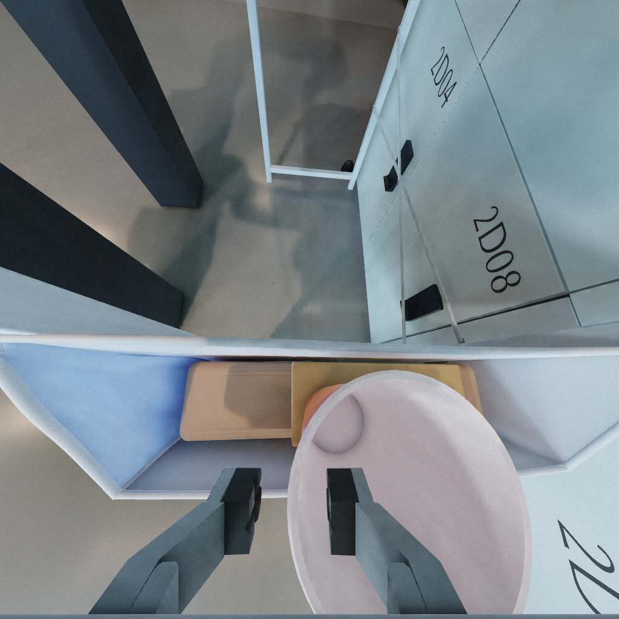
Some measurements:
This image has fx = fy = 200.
The z-distance from the camera to pixel column 237, row 387 is 21.1 cm.
In camera coordinates, pixel column 538, row 112 has a depth of 24.0 cm.
In this photo, of pixel column 601, row 504 and pixel column 427, row 388, the one closer to the camera is pixel column 427, row 388.
